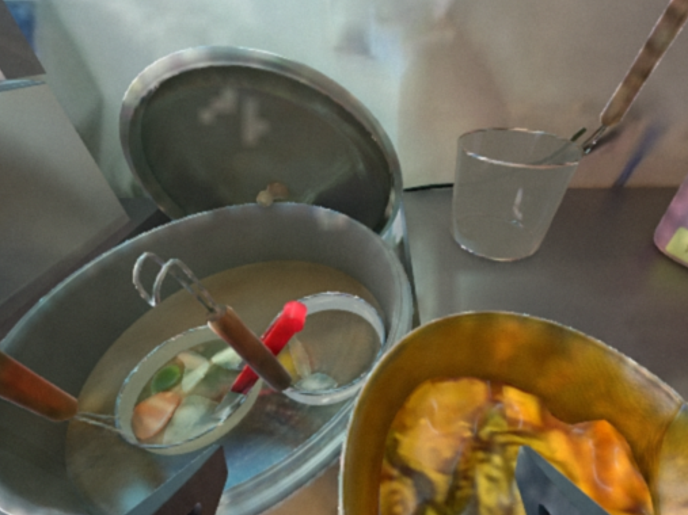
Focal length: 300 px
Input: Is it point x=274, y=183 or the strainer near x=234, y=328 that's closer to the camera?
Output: The strainer near x=234, y=328.
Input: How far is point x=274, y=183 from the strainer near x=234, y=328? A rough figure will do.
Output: About 14 in.
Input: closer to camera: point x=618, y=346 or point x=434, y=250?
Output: Point x=618, y=346.
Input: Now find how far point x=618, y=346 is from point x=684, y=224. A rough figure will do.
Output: About 9 in.
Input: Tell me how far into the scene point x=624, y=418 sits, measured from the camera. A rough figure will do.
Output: About 7 in.
